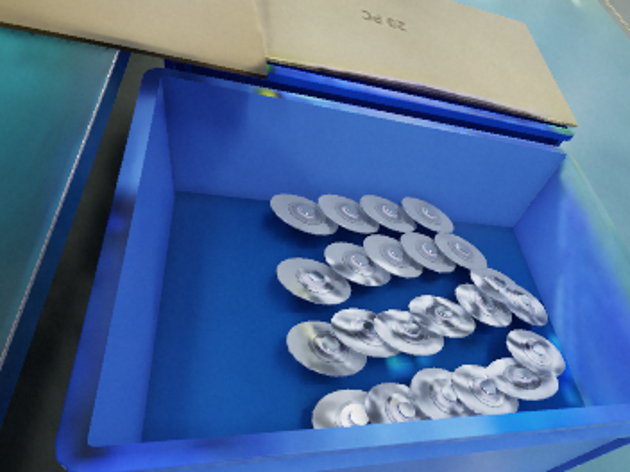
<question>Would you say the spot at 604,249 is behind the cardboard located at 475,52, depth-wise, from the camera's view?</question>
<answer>no</answer>
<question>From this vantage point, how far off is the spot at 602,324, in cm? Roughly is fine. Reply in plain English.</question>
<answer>The distance between the camera and the spot at 602,324 comes out to 54 cm.</answer>
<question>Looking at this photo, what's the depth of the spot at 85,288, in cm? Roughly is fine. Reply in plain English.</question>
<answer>From where the picture was taken, the spot at 85,288 is about 112 cm away.</answer>
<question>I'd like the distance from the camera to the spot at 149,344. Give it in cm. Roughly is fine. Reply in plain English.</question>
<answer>Measured from the camera, the spot at 149,344 is 53 cm away.</answer>
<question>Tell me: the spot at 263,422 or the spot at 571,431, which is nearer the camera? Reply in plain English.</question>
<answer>Of the spot at 263,422 and the spot at 571,431, the one in front from the camera's view is the spot at 571,431.</answer>
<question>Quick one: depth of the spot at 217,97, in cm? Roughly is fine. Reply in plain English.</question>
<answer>In camera coordinates, the spot at 217,97 has a depth of 60 cm.</answer>
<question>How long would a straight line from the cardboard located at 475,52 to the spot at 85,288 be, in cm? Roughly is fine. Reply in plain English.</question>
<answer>Between the cardboard located at 475,52 and the spot at 85,288, the distance is 95 cm.</answer>
